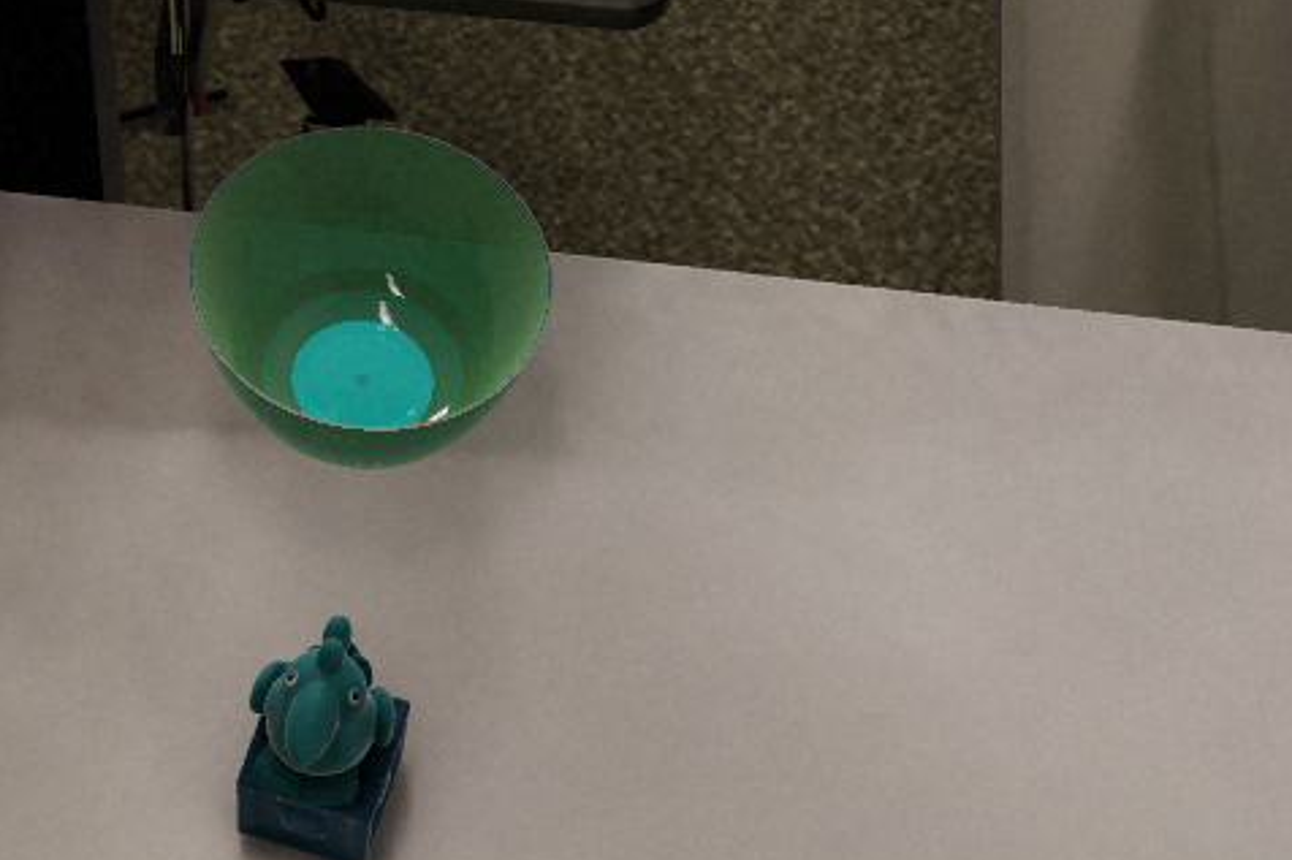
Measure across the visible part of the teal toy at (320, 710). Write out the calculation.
True span ≈ 5.4 cm
Endpoints: (253, 710), (393, 710)
Apparent span = 393 - 253 = 140 px
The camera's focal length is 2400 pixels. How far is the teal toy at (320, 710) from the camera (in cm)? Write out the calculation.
Distance = focal length · true span / apparent span = 2400 · 5.4 / 140 = 92.6 cm
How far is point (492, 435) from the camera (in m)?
1.054
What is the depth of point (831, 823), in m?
0.980
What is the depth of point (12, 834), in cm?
96.5
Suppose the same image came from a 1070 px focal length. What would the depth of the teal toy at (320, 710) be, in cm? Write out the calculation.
Distance = focal length · true span / apparent span = 1070 · 5.4 / 140 = 41.3 cm
